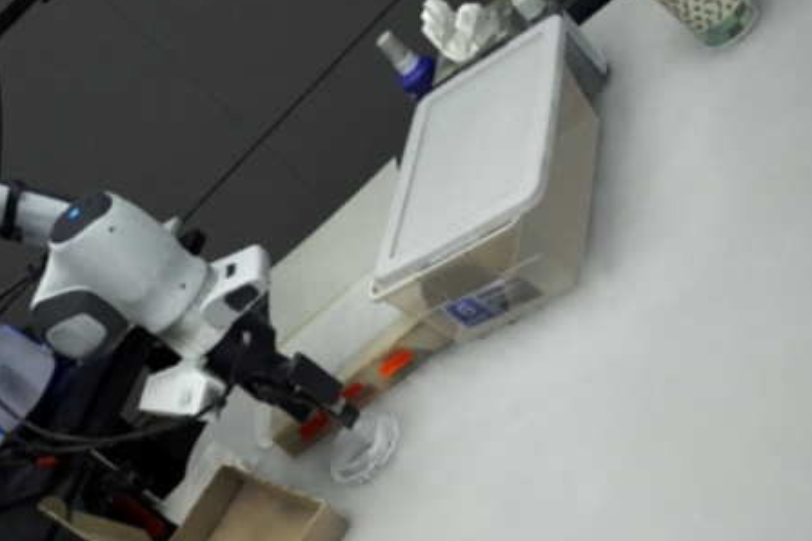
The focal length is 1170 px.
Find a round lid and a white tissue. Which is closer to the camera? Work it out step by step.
Round lid: pixel (349, 460), depth ≈ 121.9 cm
White tissue: pixel (473, 29), depth ≈ 135.3 cm
Compare the depths: 121.9 < 135.3
Answer: round lid
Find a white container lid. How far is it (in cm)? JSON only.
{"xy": [465, 157], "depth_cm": 121.2}
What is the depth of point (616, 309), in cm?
107.1
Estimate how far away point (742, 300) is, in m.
0.953
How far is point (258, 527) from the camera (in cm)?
130.8
